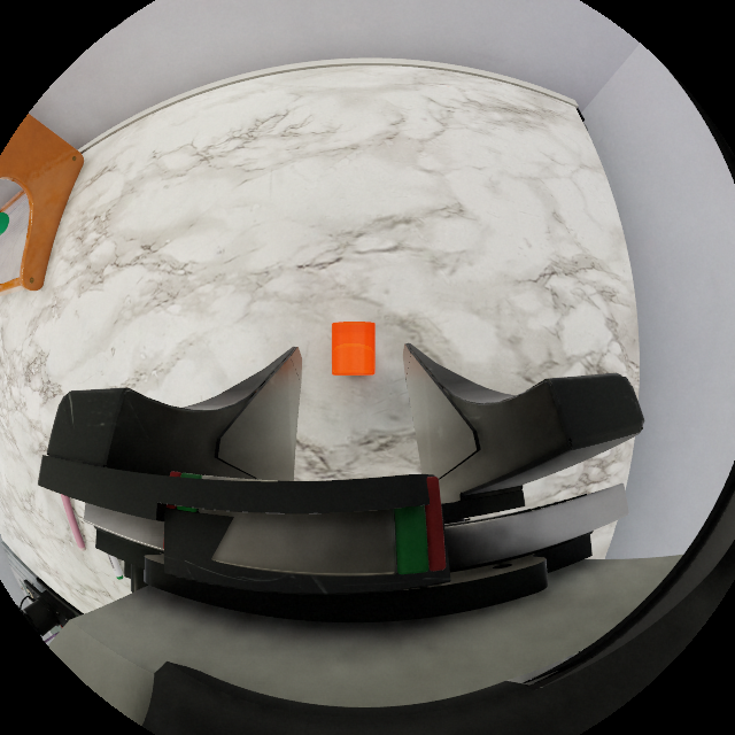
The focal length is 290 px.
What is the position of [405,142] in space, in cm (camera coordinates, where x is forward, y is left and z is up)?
(18.1, -3.0, 17.6)

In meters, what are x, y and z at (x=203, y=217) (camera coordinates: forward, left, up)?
(0.182, 0.127, 0.116)

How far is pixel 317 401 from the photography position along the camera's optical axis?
0.181m

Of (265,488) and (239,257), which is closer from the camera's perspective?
(265,488)

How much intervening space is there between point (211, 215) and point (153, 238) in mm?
60

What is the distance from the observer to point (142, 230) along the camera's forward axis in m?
0.182

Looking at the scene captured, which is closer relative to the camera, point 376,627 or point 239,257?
point 376,627

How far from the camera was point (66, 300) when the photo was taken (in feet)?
0.597

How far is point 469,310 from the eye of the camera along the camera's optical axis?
0.181 meters

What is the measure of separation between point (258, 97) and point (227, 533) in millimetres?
332

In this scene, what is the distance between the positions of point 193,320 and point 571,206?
317mm

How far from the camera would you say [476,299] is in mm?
181

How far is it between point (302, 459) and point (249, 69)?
0.397 meters

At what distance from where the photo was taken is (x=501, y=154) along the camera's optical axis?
0.181m

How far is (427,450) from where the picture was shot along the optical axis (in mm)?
109

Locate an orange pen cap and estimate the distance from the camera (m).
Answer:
[353, 362], 0.166 m

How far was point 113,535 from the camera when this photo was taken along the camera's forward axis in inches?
1.13

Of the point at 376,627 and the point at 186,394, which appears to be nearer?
the point at 376,627
